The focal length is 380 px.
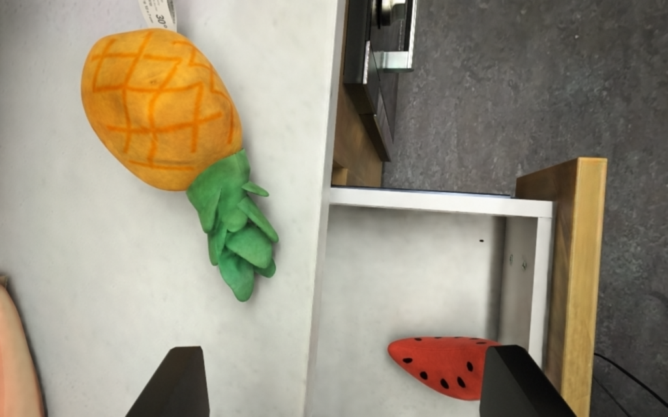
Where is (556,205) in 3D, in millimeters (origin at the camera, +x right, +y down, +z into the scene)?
(171, -2, 289)

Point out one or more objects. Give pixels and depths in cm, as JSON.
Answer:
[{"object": "watermelon plush toy", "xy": [449, 375], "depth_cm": 32.7}, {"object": "pineapple plush toy", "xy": [163, 85], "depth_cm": 18.4}]

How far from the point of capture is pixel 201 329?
0.889 feet

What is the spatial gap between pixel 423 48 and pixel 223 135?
1047mm

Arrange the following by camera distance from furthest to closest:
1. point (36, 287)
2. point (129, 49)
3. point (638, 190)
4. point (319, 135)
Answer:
point (638, 190)
point (36, 287)
point (319, 135)
point (129, 49)

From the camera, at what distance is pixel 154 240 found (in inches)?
11.01

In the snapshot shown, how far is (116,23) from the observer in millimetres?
290

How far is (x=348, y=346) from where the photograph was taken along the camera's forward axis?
16.21 inches

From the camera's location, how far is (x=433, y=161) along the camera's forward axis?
3.580 feet

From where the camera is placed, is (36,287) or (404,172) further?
(404,172)

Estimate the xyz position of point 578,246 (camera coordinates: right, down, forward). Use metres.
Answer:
(0.168, 0.026, 0.259)

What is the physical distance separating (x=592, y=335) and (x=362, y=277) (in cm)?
21.2

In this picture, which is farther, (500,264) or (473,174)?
(473,174)

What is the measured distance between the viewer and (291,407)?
10.11 inches

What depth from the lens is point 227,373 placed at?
0.266 metres

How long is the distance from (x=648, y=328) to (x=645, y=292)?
0.091 metres

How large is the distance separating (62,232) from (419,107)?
38.67 inches

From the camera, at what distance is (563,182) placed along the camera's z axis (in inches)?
11.02
